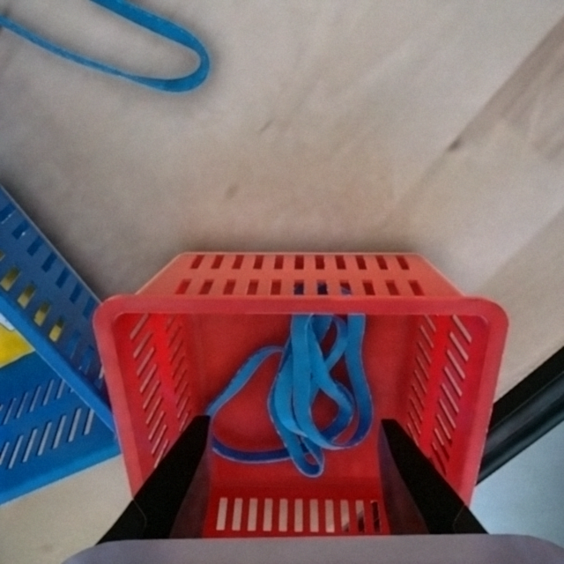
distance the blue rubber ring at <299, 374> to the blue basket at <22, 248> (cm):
10.4
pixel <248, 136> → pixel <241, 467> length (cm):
15.4
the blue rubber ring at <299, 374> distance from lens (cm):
20.6
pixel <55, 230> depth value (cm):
20.5
